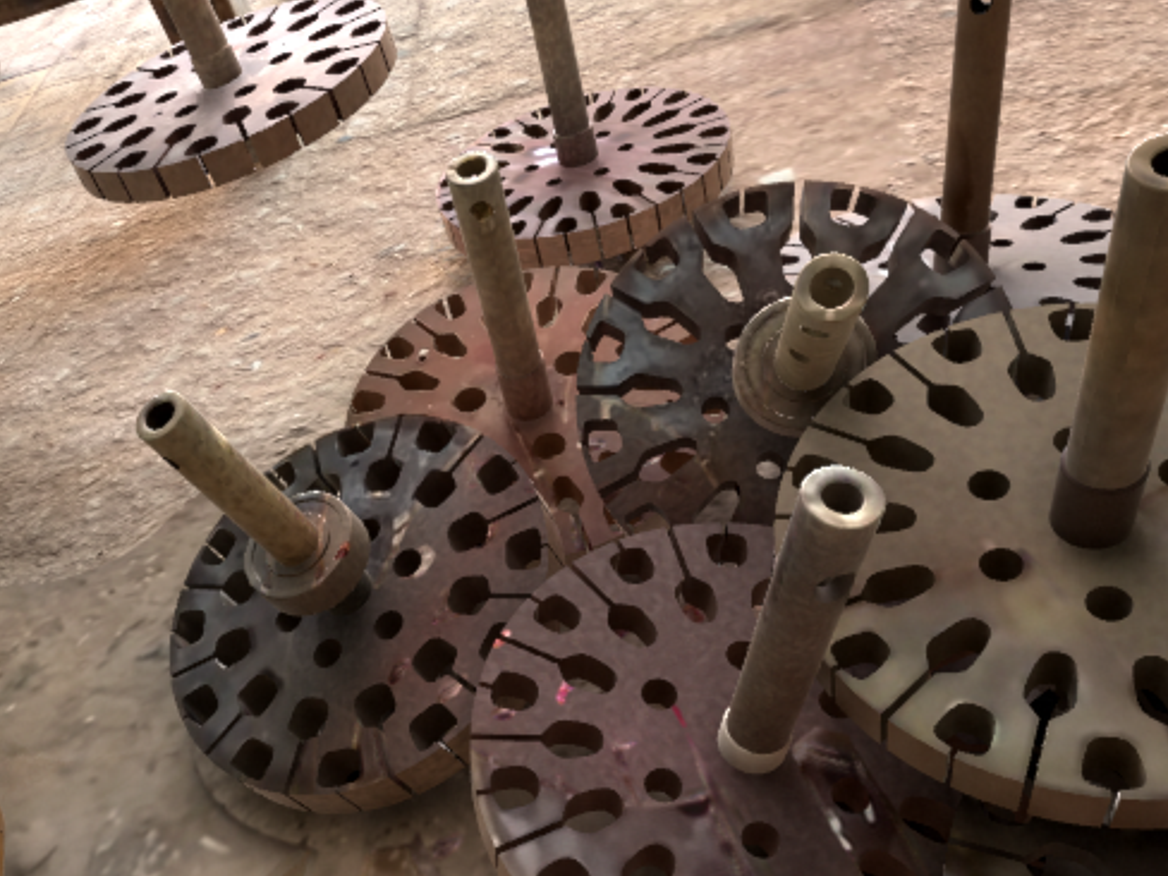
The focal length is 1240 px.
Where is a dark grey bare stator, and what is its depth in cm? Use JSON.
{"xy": [798, 343], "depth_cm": 30.3}
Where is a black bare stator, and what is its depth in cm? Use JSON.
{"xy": [331, 570], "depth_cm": 36.4}
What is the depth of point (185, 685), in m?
0.41
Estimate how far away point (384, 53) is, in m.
0.47
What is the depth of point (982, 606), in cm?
28.1
